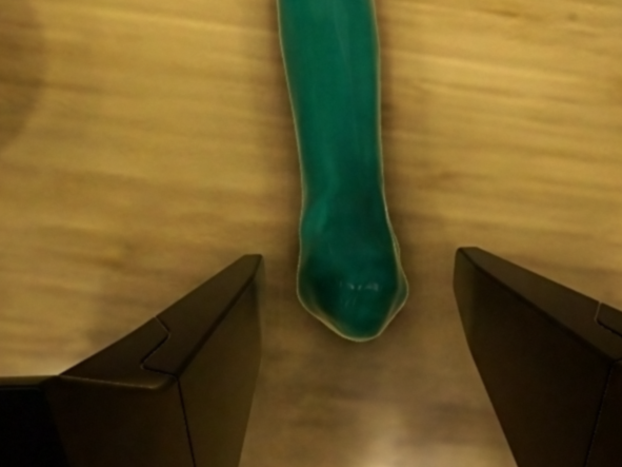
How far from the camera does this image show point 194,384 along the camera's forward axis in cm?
6.5

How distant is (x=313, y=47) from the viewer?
12.0 centimetres

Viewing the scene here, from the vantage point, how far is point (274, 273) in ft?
0.432

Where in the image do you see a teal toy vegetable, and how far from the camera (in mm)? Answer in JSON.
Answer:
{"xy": [316, 50], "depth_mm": 120}

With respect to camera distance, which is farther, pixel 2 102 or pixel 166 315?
pixel 2 102

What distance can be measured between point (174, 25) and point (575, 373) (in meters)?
0.129

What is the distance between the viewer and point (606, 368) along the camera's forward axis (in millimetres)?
60

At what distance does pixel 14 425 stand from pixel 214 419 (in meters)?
0.039

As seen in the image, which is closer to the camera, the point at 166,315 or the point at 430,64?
the point at 166,315

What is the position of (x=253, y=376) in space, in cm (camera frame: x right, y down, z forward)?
(-1.1, 2.7, 9.5)

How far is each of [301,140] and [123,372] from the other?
7.6 cm

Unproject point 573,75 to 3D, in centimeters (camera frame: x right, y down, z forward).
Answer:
(7.4, -4.4, 14.4)

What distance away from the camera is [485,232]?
0.135 meters

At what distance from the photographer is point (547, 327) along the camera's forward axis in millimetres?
72

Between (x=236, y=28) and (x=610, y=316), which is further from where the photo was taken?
(x=236, y=28)

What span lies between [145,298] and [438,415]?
0.079 meters

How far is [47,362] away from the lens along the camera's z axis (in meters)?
0.126

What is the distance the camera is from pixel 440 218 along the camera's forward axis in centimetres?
13.6
